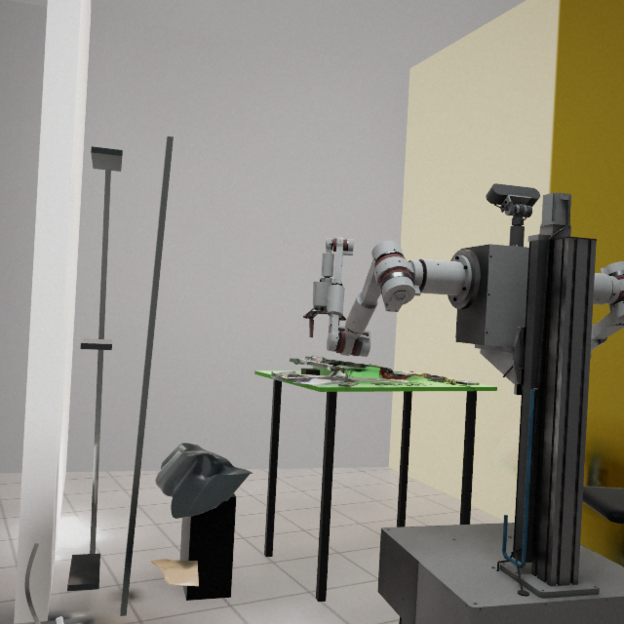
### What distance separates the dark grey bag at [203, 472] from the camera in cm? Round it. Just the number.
239

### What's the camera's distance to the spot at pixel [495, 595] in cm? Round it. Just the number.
160

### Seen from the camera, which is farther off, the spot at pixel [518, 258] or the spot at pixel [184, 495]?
spot at pixel [184, 495]

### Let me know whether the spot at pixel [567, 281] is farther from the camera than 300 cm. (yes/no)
no

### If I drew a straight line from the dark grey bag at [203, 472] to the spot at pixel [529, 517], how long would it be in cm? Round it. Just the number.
116

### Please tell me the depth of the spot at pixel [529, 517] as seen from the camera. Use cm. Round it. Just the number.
171

